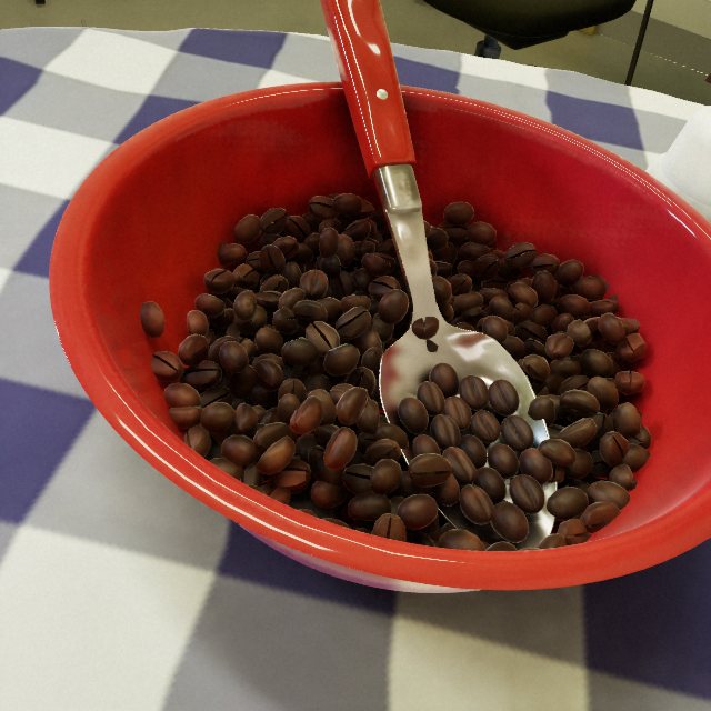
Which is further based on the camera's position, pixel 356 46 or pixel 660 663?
pixel 356 46

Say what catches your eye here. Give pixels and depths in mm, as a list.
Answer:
- coffee bean (479, 394): 187 mm

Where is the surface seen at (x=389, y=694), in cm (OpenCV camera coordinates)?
(0.7, 7.1, 15.4)

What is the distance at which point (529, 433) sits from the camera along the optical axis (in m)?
0.178

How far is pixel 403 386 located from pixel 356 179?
7.6 centimetres

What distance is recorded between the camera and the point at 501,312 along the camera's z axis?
21.2 centimetres

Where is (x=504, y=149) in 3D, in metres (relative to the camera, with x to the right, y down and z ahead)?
(0.045, -0.063, 0.223)

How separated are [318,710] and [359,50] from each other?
168 mm

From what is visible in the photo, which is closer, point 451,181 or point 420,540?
point 420,540

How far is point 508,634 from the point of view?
16.7cm

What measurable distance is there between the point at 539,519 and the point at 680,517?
47mm

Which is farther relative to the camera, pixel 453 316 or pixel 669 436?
pixel 453 316

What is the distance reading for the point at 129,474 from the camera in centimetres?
18.1

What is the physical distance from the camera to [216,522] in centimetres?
17.6

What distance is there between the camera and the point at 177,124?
7.49 inches

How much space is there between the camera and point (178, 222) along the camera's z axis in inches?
7.75

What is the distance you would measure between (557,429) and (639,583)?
4.2 cm

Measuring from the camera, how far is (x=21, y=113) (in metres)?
0.284
